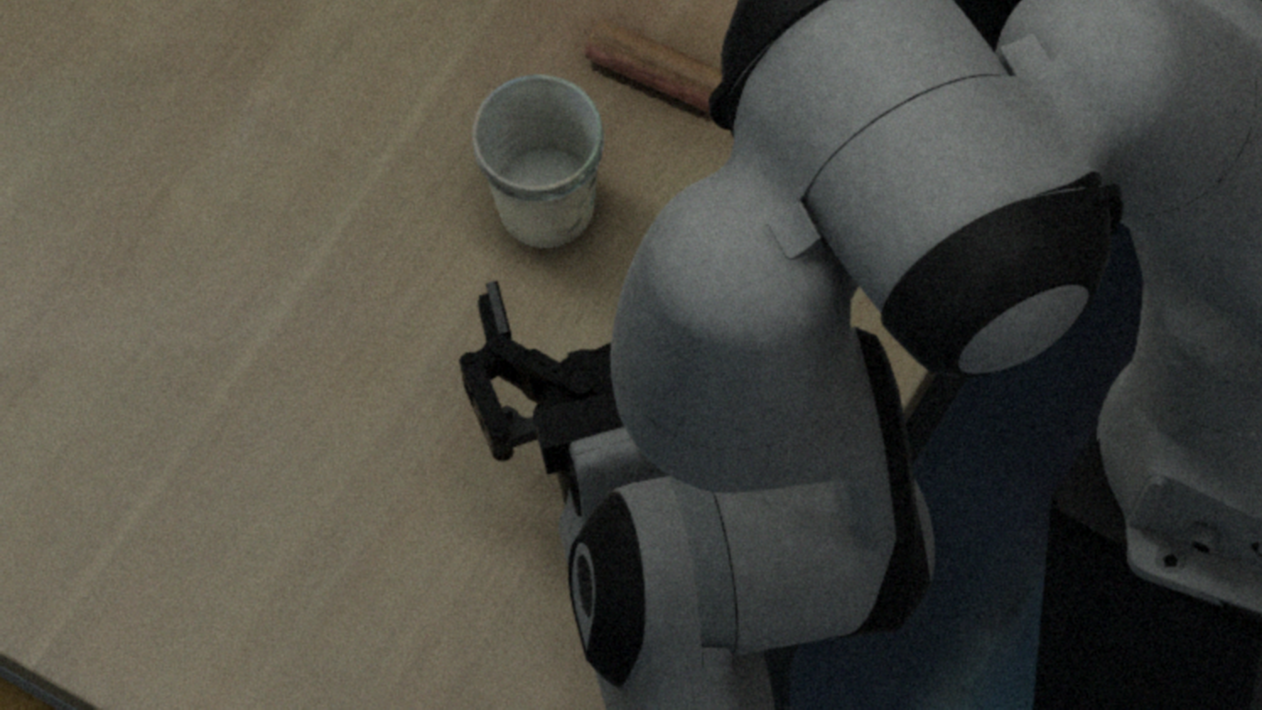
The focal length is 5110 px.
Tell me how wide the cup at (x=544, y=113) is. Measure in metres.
0.07
